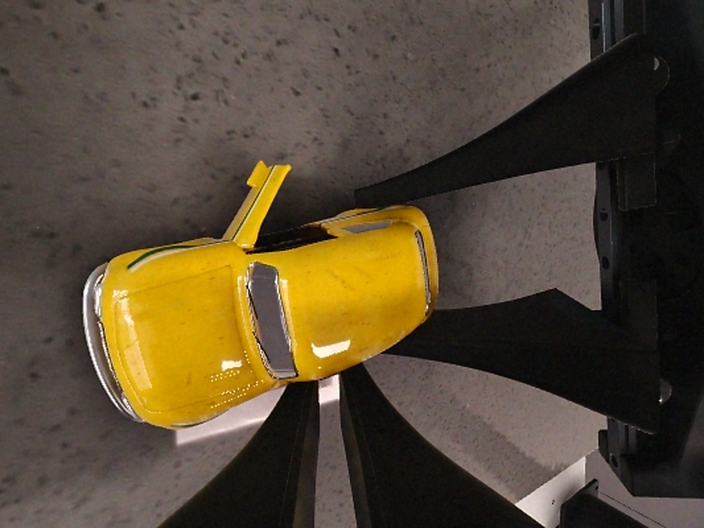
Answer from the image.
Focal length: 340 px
The depth at point (33, 417) is 7.7 centimetres.
From the viewpoint of this photo, the yellow toy car at (353, 292) is 7.9 centimetres away.
Measured from the camera, point (587, 145) is 8.2 centimetres away.
Along the camera's viewing axis, point (326, 522) is 12.7 centimetres out.
Ranking point (651, 232) and point (50, 386) by depth, the farther comes out as point (651, 232).
The depth at point (418, 364) is 15.0 centimetres.
